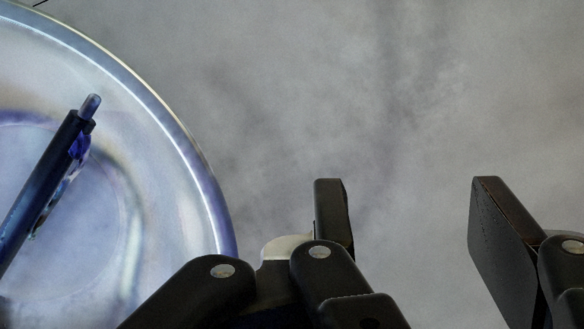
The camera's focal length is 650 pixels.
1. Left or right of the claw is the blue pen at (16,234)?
left
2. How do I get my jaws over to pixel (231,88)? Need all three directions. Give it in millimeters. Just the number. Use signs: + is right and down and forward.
(-55, -1, 119)
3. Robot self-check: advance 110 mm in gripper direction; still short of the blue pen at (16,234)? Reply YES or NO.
NO
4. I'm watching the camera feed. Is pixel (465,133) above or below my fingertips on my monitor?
above
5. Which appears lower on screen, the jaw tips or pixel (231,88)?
the jaw tips
